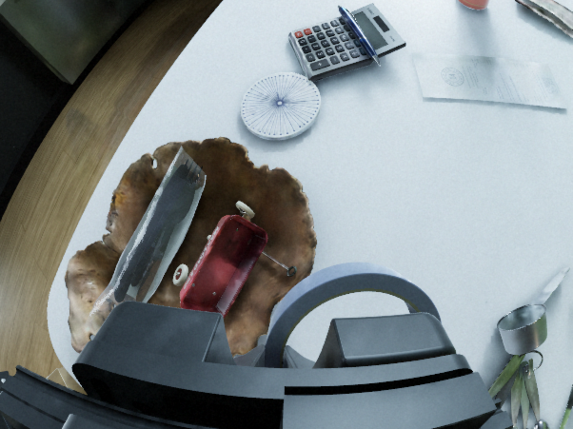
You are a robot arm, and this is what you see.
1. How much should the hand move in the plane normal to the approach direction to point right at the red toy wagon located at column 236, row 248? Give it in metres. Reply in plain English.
Go 0.039m left and 0.020m down.
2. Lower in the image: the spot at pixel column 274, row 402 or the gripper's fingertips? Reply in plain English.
In the image, the spot at pixel column 274, row 402 appears lower than the gripper's fingertips.
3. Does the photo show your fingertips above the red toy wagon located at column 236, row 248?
No.
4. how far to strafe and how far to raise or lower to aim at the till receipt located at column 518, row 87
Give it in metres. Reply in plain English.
Move the gripper 0.335m right and 0.153m up.
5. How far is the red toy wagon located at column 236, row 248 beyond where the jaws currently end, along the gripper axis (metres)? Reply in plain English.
Around 0.136m to go.
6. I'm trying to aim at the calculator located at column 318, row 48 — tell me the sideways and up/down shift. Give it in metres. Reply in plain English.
Translate 0.049m right and 0.176m up.
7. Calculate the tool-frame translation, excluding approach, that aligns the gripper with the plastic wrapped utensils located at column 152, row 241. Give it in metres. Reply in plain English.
The gripper should go 0.122m left and 0.016m down.
